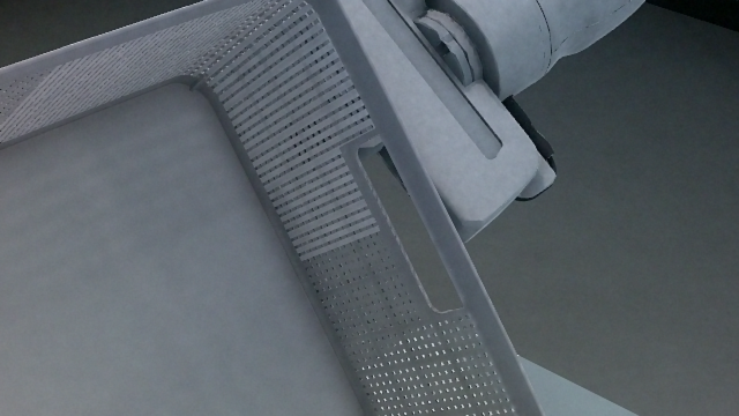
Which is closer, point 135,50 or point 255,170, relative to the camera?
point 135,50

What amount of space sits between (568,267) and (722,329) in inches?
13.66

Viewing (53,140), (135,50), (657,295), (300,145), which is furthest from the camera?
(657,295)

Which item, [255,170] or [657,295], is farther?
[657,295]

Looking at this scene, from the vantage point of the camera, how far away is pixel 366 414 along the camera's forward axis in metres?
0.739

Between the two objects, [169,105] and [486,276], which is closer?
[169,105]

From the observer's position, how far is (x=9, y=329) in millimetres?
604

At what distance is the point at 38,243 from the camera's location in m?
0.626

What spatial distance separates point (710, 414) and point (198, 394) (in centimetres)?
173.3

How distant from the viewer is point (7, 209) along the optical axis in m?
0.620

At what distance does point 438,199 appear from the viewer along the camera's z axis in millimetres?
657

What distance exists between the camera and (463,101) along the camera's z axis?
72.9 cm

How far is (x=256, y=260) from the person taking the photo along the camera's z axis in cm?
71.7

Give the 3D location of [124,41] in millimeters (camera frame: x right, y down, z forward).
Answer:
(-113, -77, 558)

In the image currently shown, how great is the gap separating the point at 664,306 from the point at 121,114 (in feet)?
6.569

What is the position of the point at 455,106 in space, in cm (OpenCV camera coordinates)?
(5.2, -6.1, 72.6)

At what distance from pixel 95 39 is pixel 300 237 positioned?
0.736 ft

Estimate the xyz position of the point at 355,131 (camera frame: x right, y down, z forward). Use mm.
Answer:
(-8, -42, 669)

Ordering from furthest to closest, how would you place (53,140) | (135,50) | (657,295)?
(657,295) > (53,140) > (135,50)

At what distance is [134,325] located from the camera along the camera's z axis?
65.1 cm

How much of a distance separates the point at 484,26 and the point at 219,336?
23.9 centimetres

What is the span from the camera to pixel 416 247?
103.60 inches

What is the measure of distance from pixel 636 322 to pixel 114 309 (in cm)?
194.2
